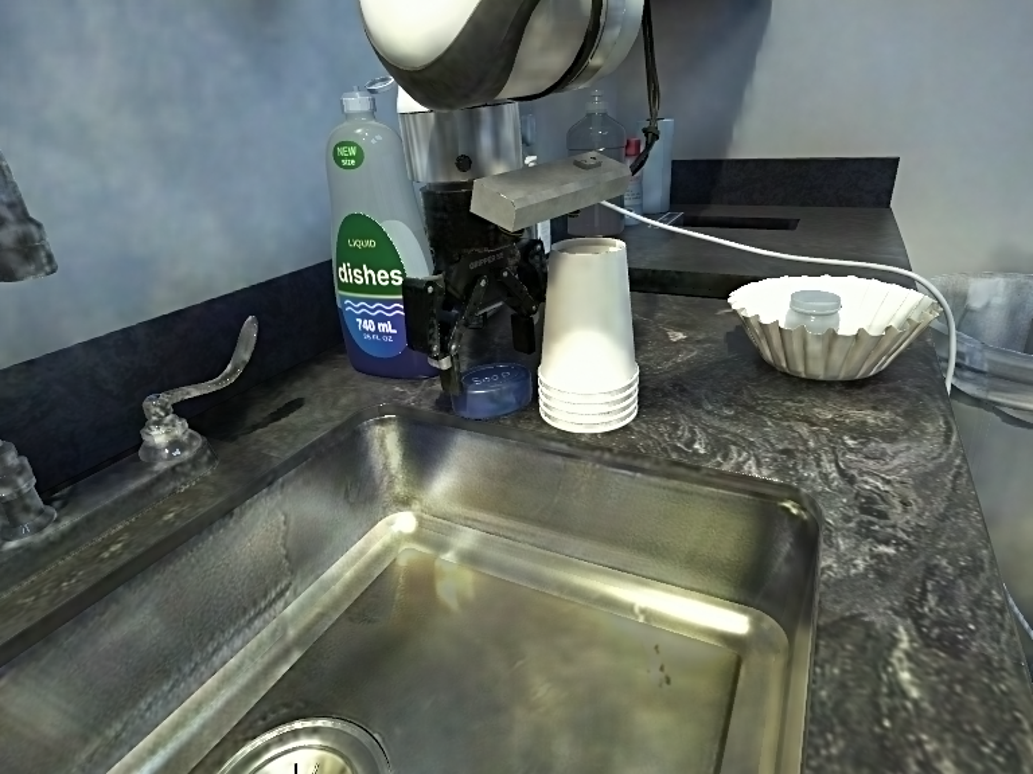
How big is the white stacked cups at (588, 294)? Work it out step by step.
Actual span ~ 12.9 cm
Opposite edges: (588, 238), (588, 393)
Apparent span = 393 - 238 = 155 px
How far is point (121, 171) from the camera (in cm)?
48.2
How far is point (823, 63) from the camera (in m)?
1.251
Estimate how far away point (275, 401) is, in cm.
57.6
